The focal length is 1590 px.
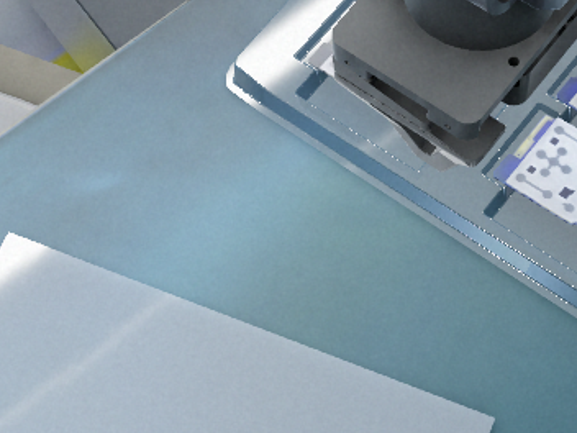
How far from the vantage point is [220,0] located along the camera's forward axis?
2.801 ft

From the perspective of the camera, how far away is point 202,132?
2.687ft

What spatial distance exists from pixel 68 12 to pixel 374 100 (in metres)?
0.936

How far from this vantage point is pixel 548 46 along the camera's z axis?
0.584 metres

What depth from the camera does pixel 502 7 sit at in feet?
1.732

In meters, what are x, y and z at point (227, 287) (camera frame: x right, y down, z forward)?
(-0.030, 0.035, 0.780)

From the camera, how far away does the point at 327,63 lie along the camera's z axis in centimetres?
81.4

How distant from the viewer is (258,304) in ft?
2.542

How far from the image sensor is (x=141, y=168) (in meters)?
0.812

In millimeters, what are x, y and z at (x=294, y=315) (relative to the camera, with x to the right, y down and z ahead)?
(2, 48, 771)

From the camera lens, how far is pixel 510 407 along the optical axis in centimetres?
74.3

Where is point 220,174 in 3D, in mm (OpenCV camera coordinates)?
(-35, -21, 807)

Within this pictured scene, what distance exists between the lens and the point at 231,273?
2.569 ft
